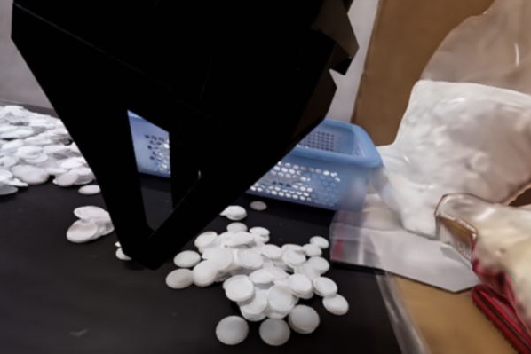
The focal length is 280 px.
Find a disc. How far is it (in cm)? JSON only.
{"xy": [270, 330], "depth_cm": 14.0}
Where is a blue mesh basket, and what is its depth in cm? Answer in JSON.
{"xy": [349, 192], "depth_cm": 26.5}
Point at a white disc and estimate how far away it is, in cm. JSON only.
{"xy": [298, 279], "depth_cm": 17.0}
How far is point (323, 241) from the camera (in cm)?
22.4
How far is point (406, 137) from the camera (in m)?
0.29
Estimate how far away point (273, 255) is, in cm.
18.8
